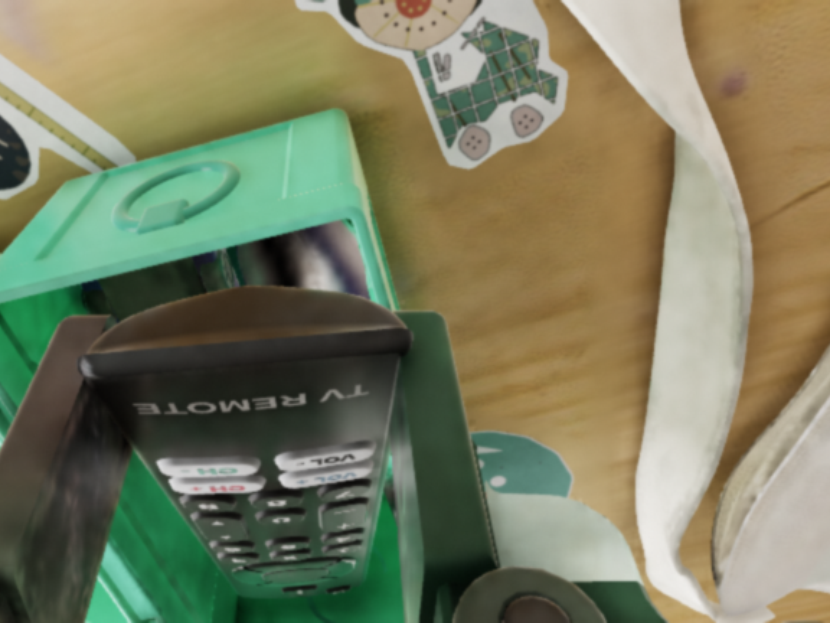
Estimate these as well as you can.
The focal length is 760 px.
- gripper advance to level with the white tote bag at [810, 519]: 7 centimetres
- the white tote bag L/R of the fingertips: right
